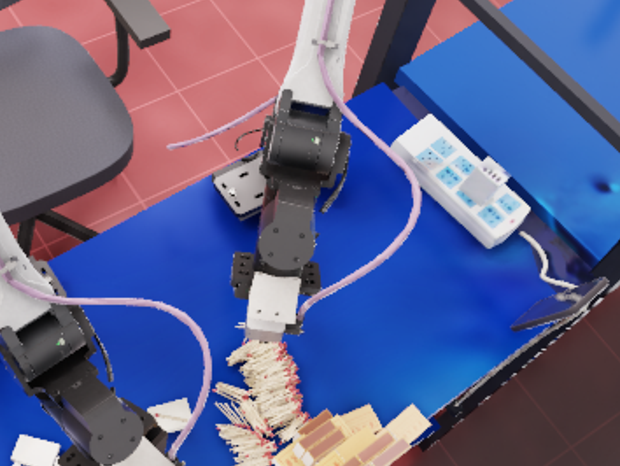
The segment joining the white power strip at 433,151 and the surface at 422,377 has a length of 36 cm.
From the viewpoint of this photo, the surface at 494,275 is 116 cm away.
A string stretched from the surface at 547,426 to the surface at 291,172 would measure 151 cm.
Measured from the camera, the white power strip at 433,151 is 122 cm away.
